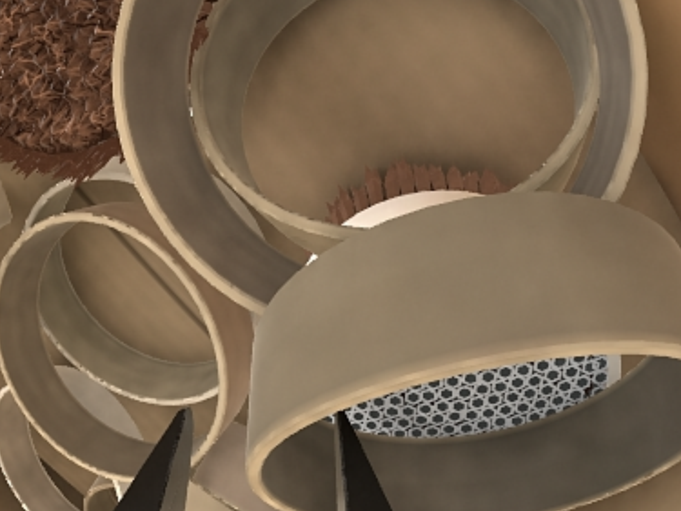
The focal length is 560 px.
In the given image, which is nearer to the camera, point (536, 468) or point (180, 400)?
point (536, 468)

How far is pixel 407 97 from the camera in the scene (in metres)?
0.160

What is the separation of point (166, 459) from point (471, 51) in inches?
5.17

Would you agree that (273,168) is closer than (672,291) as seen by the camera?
No

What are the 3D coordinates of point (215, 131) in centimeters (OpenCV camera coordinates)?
(-2.7, -2.7, 11.7)

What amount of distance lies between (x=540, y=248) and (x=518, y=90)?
10.2 centimetres

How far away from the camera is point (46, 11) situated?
0.379ft

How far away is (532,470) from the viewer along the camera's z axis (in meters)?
0.127

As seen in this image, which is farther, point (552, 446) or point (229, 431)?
point (229, 431)

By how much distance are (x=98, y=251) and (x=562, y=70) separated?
175 millimetres

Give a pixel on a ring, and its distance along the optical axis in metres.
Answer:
(418, 317), 0.065 metres

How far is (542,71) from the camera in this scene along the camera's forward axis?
0.491 feet

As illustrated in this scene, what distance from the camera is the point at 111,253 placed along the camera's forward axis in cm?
20.2

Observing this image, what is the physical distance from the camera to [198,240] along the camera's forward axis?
0.101 meters

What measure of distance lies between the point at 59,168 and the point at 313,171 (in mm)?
77

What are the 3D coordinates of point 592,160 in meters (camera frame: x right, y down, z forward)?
(0.045, -0.017, 0.092)

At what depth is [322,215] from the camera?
0.596ft

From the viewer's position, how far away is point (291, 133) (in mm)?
171
